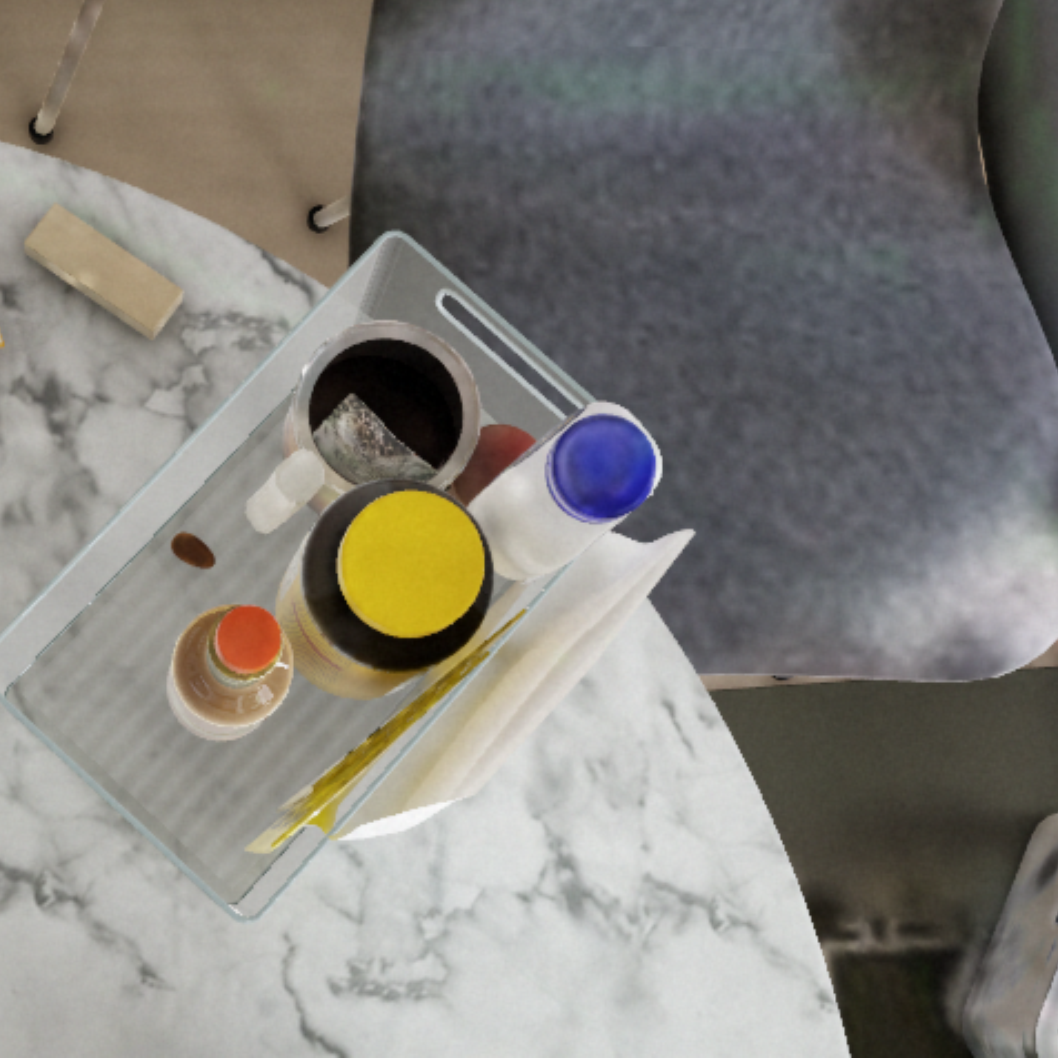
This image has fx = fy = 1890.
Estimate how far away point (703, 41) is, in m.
1.252
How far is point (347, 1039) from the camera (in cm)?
82.0
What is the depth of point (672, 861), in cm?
85.3
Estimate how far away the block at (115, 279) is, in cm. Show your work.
True size ≈ 7.5 cm
Endpoints: (37, 225), (170, 317)
Size in the image = √((170 − 37)² + (317 − 225)²) = 162 px
Distance = focal length × true size ÷ size in the image = 1890 × 7.5 ÷ 162 = 87.5 cm
